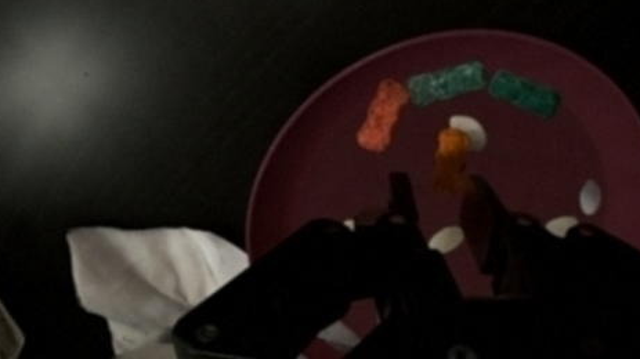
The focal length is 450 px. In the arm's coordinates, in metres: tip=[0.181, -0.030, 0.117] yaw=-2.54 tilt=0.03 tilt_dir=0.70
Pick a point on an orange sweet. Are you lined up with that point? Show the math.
Orange sweet: pixel (455, 160)
Going straight down, the gripper lands at: (426, 176)
Error right in the picture ≈ 0.009 m
Error up in the picture ≈ 0.012 m
Picture right, in the arm's axes = (cos(yaw), sin(yaw)) = (cos(-2.54), sin(-2.54)) = (-0.824, -0.566)
Picture up, in the arm's axes = (-sin(yaw), cos(yaw)) = (0.566, -0.824)
Move = error right × picture right + error up × picture up = 0.009 × (-0.824, -0.566) + 0.012 × (0.566, -0.824) = (-0.001, -0.015) m
Target = tip + move = (0.181, -0.030) + (-0.001, -0.015) = (0.180, -0.045) m
Distance to move = √((-0.001)² + (-0.015)²) = 0.015 m
Lined up (within 0.02 m)? 0.015 < 0.02, so yes
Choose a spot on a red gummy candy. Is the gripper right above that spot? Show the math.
Red gummy candy: pixel (371, 133)
Going straight down, the gripper lands at: (426, 176)
Error right in the picture ≈ -0.025 m
Error up in the picture ≈ 0.021 m
Picture right, in the arm's axes = (cos(yaw), sin(yaw)) = (cos(-2.54), sin(-2.54)) = (-0.824, -0.566)
Picture up, in the arm's axes = (-sin(yaw), cos(yaw)) = (0.566, -0.824)
Move = error right × picture right + error up × picture up = -0.025 × (-0.824, -0.566) + 0.021 × (0.566, -0.824) = (0.032, -0.003) m
Target = tip + move = (0.181, -0.030) + (0.032, -0.003) = (0.213, -0.033) m
Distance to move = √(0.032² + (-0.003)²) = 0.032 m
Lined up (within 0.02 m)? 0.032 ≥ 0.02, so no
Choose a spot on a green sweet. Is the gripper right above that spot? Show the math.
Green sweet: pixel (523, 94)
Going straight down, the gripper lands at: (426, 176)
Error right in the picture ≈ 0.034 m
Error up in the picture ≈ 0.041 m
Picture right, in the arm's axes = (cos(yaw), sin(yaw)) = (cos(-2.54), sin(-2.54)) = (-0.824, -0.566)
Picture up, in the arm's axes = (-sin(yaw), cos(yaw)) = (0.566, -0.824)
Move = error right × picture right + error up × picture up = 0.034 × (-0.824, -0.566) + 0.041 × (0.566, -0.824) = (-0.005, -0.053) m
Target = tip + move = (0.181, -0.030) + (-0.005, -0.053) = (0.176, -0.083) m
Distance to move = √((-0.005)² + (-0.053)²) = 0.053 m
Lined up (within 0.02 m)? 0.053 ≥ 0.02, so no
